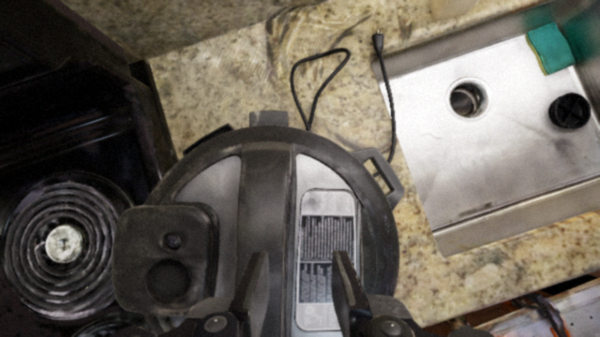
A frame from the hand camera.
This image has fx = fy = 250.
How do I get my jaws over to the spot at pixel [115, 283]? Need all three directions. Give it in centimetres. A rough figure will do.
=> 14 centimetres left, 5 centimetres down, 7 centimetres forward
How do I get my jaws over to the spot at pixel [252, 229]? Need all three directions. Give it in centimetres. A rough figure will do.
=> 3 centimetres left, 0 centimetres up, 4 centimetres forward
How far ahead along the tool axis is the spot at pixel [313, 271] from the TCP, in centimetres? A rough figure will do.
=> about 7 centimetres
In order to align with the spot at pixel [313, 271], should the arm translate left or right?
=> right
